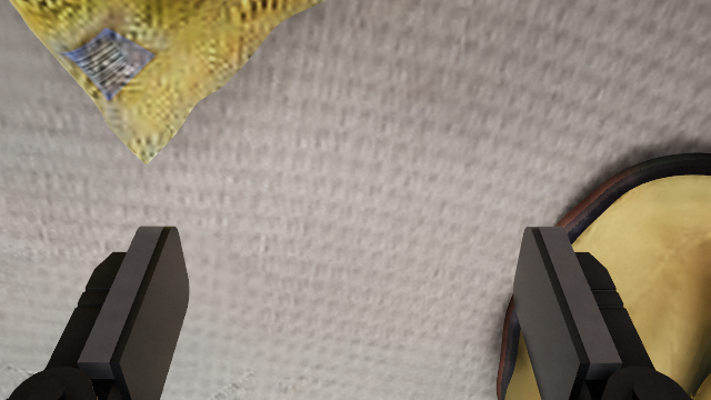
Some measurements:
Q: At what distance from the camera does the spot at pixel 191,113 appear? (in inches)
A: Roughly 9.4 inches from the viewpoint.
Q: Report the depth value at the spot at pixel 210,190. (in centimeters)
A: 25.9 centimeters or so.
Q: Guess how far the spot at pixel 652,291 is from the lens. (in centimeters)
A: The camera is 26.2 centimeters from the spot at pixel 652,291.
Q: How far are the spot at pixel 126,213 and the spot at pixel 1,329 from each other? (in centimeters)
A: roughly 10.3 centimeters
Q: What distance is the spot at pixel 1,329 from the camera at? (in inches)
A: That's 12.1 inches.
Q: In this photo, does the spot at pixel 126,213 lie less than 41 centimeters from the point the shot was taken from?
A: yes
